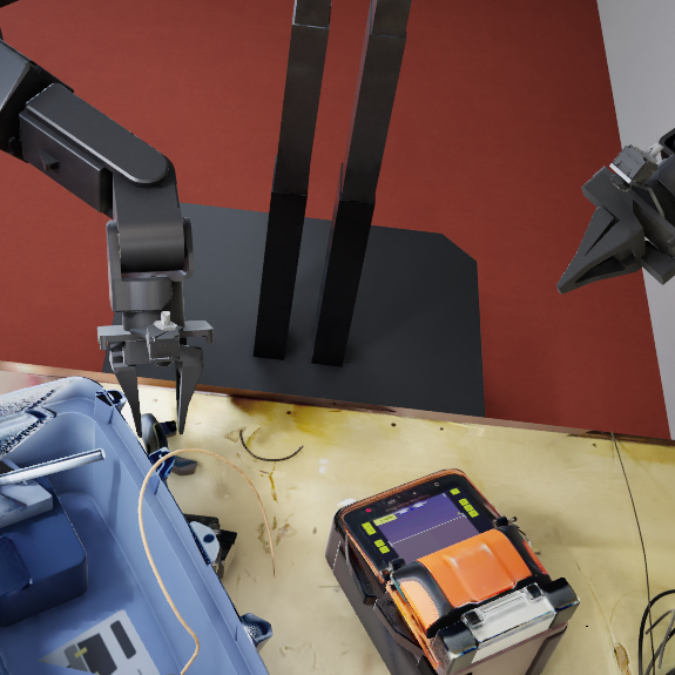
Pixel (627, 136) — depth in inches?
From the lens, pixel (627, 136) is about 108.0 inches away.
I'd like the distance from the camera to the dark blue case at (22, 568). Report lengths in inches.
The range from the camera to the dark blue case at (22, 568) is 38.4 inches.
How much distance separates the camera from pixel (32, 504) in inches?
Relative to the camera, pixel (32, 504) sits at a depth of 39.3 inches.
